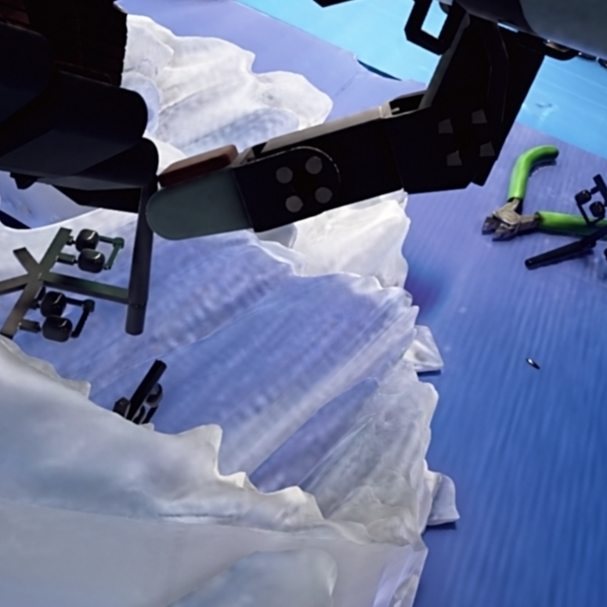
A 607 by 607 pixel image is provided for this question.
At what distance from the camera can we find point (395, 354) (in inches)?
10.06

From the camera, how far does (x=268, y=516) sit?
0.613 feet

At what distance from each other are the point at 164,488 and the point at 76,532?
0.02 metres

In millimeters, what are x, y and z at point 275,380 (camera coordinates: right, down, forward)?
(-8, 22, 260)

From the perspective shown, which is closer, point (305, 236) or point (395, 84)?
point (305, 236)

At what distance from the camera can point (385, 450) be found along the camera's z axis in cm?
22.8

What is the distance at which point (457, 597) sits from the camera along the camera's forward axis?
0.26 m

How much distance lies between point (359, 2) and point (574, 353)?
1.261ft

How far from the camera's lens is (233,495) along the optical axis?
18.8 cm

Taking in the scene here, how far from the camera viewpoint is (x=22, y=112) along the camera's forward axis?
0.518 ft

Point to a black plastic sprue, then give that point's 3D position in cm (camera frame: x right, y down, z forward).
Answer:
(135, 413), at (-4.3, 2.8, 22.9)

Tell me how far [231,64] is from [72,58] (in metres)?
0.18

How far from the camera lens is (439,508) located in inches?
11.09

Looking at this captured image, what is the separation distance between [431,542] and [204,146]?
189mm

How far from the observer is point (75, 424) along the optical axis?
0.614 feet

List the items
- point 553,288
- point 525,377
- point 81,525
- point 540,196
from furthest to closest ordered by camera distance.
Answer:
point 540,196 → point 553,288 → point 525,377 → point 81,525

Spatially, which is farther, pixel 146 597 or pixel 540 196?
pixel 540 196

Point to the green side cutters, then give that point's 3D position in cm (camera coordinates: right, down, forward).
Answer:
(511, 222), at (10.0, -3.9, 43.3)

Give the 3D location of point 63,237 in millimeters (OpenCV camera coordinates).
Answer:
(-69, -19, 260)
